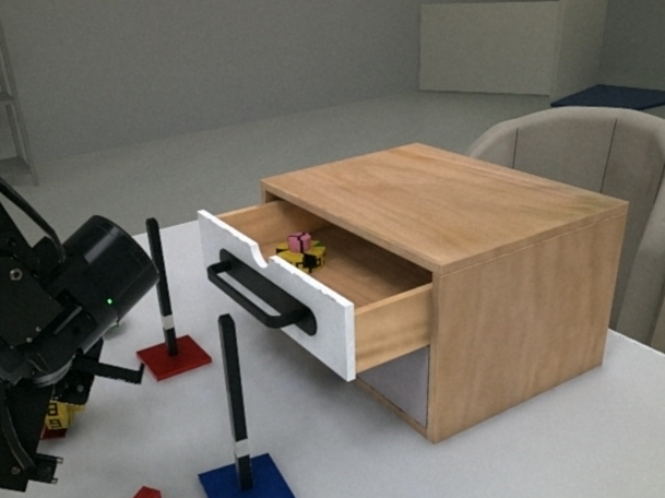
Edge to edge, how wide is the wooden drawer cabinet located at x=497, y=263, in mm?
The breadth of the wooden drawer cabinet located at x=497, y=263 is about 493 millimetres.
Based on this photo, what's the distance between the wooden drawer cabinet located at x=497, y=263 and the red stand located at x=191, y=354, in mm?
The actual distance between the wooden drawer cabinet located at x=497, y=263 and the red stand located at x=191, y=354 is close to 416 millimetres.
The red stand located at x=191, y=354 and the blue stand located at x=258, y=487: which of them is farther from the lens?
For the red stand located at x=191, y=354 versus the blue stand located at x=258, y=487, the deeper object is the red stand.
